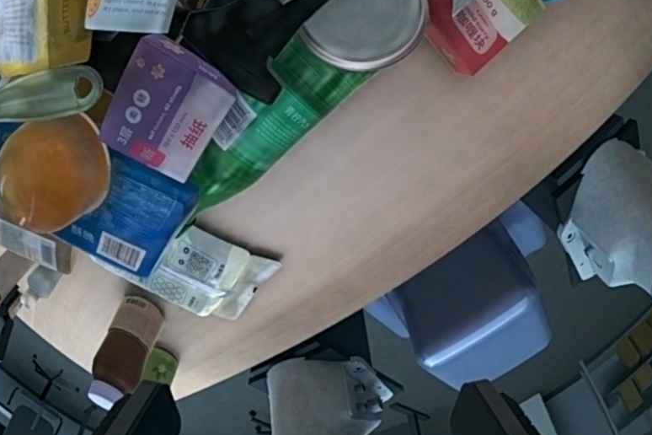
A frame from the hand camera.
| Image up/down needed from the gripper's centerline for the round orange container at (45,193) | up |
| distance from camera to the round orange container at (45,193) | 11 centimetres |
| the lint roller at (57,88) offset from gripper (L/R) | 13 centimetres to the left |
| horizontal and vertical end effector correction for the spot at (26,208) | 15 centimetres to the left / 5 centimetres up |
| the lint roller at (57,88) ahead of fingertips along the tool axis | 5 centimetres |
